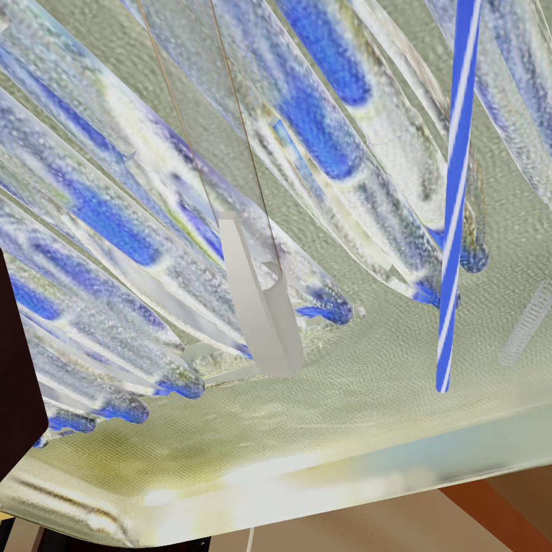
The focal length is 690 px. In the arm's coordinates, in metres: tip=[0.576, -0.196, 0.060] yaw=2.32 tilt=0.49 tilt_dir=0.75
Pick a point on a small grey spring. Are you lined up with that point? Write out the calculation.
Small grey spring: at (551, 301)
Where the gripper would land: (438, 53)
Error right in the picture ≈ 0.027 m
Error up in the picture ≈ -0.054 m
Picture right, in the arm's axes = (cos(yaw), sin(yaw)) = (cos(2.32), sin(2.32)) = (-0.681, 0.732)
Picture up, in the arm's axes = (-sin(yaw), cos(yaw)) = (-0.732, -0.681)
Move = error right · picture right + error up · picture up = 0.027 · (-0.681, 0.732) + (-0.054) · (-0.732, -0.681) = (0.021, 0.057) m
Target = tip + move = (0.576, -0.196) + (0.021, 0.057) = (0.597, -0.139) m
Distance to move = √(0.021² + 0.057²) = 0.061 m
Lined up (within 0.02 m)? 0.061 ≥ 0.02, so no
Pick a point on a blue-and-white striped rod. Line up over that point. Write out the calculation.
Blue-and-white striped rod: at (470, 40)
Where the gripper would land: (438, 53)
Error right in the picture ≈ 0.004 m
Error up in the picture ≈ 0.010 m
Picture right, in the arm's axes = (cos(yaw), sin(yaw)) = (cos(2.32), sin(2.32)) = (-0.681, 0.732)
Picture up, in the arm's axes = (-sin(yaw), cos(yaw)) = (-0.732, -0.681)
Move = error right · picture right + error up · picture up = 0.004 · (-0.681, 0.732) + 0.010 · (-0.732, -0.681) = (-0.010, -0.004) m
Target = tip + move = (0.576, -0.196) + (-0.010, -0.004) = (0.566, -0.200) m
Distance to move = √((-0.010)² + (-0.004)²) = 0.011 m
Lined up before moving (within 0.02 m)? 0.011 < 0.02, so yes
